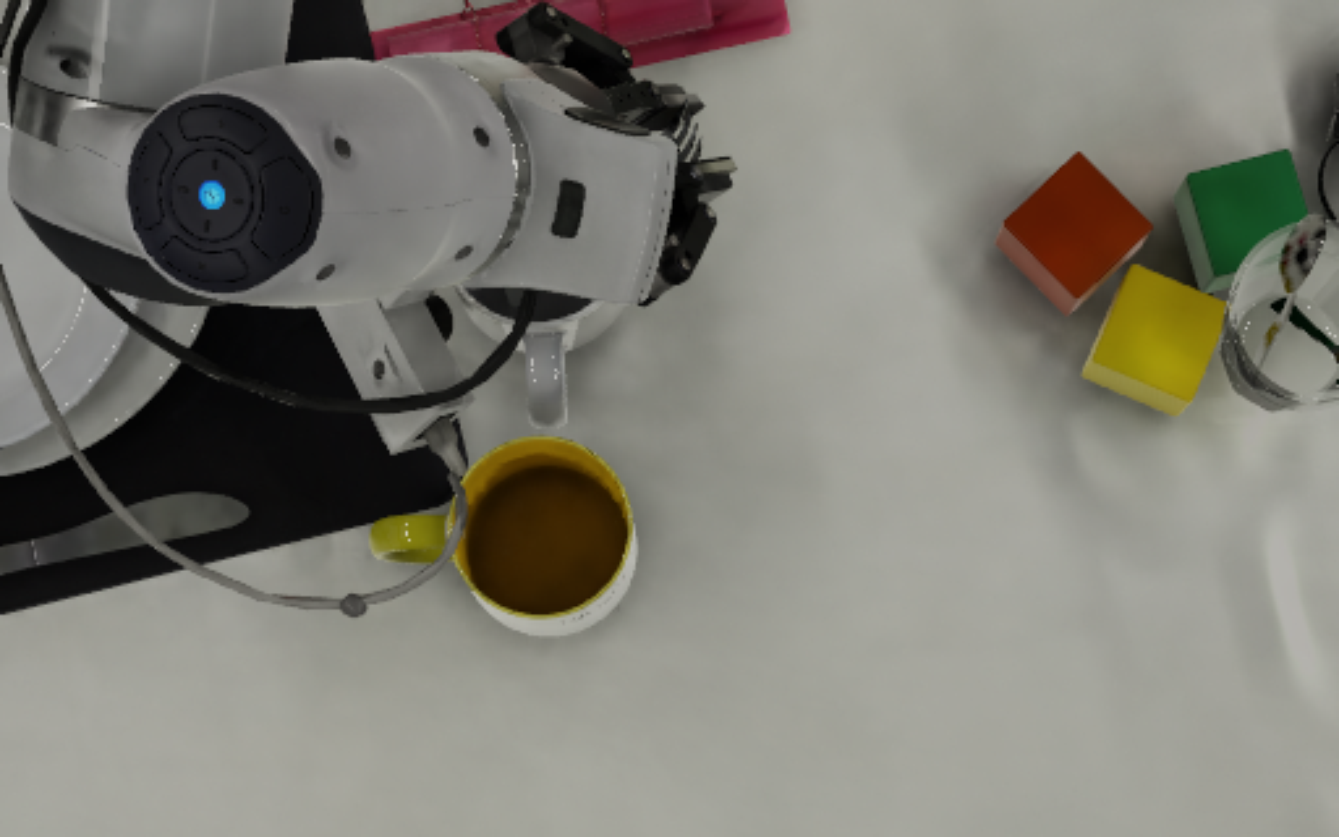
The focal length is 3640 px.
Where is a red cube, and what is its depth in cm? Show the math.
Location: (1076, 244)
Edges: (1033, 193), (1113, 274)
Size in pixels = sqrt((1113 - 1033)^2 + (274 - 193)^2) = 114 px
Actual size: about 5.3 cm
Depth = focal length * actual size / size in pixels = 3640 * 5.3 / 114 = 169.2 cm
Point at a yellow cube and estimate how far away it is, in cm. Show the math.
Location: (1165, 330)
Edges: (1106, 319), (1207, 362)
Size in pixels = sqrt((1207 - 1106)^2 + (362 - 319)^2) = 110 px
Actual size: about 5.0 cm
Depth = focal length * actual size / size in pixels = 3640 * 5.0 / 110 = 165.5 cm
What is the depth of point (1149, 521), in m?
1.692
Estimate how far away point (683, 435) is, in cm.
170.0
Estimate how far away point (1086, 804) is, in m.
1.675
